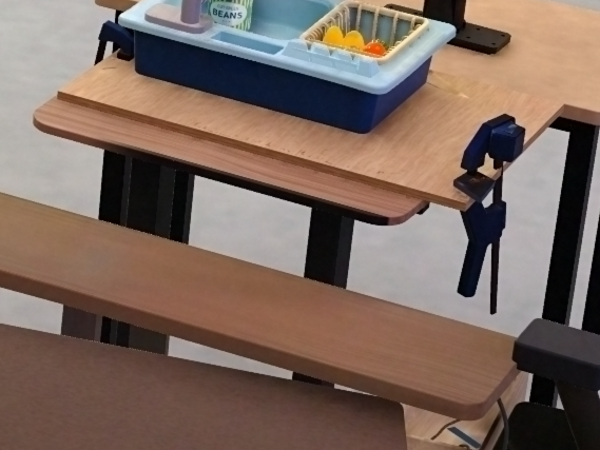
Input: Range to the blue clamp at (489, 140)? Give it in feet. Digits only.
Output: 13.6
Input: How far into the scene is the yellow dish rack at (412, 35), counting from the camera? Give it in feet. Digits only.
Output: 14.2
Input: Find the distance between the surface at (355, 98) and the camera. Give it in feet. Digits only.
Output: 13.8
